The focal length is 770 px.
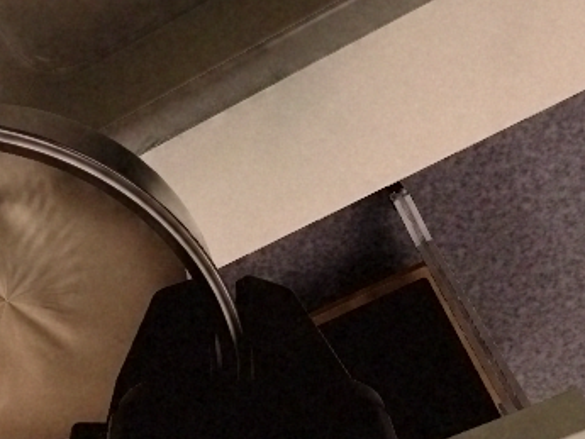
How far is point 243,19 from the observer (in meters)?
0.231

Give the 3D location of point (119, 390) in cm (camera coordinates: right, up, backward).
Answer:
(-2.5, -2.5, -11.3)

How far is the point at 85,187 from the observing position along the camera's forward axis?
148mm

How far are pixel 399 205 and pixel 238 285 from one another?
74.9 cm

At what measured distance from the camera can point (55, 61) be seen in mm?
271

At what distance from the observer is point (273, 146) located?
0.760ft

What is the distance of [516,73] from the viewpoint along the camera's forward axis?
230 mm

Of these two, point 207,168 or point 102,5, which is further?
point 102,5

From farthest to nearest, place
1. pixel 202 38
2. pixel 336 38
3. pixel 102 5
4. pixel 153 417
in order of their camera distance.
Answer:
pixel 102 5
pixel 202 38
pixel 336 38
pixel 153 417

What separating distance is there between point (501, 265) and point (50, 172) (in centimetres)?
93.6

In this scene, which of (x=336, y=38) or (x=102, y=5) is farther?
(x=102, y=5)

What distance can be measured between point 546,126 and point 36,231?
877 millimetres

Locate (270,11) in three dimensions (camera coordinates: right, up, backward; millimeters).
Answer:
(-7, 62, -225)

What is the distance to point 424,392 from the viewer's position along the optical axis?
2.524 feet

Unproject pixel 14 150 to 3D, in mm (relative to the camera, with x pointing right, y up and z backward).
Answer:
(-43, 11, -115)

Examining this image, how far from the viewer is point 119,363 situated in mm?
167

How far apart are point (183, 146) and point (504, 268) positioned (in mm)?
860

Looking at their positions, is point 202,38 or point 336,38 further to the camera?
point 202,38

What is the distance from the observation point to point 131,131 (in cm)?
21.9

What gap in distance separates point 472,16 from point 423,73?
0.021 meters

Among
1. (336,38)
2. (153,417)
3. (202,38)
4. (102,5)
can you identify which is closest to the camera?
(153,417)

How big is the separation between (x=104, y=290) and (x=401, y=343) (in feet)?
2.317

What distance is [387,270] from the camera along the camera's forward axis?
1.013m
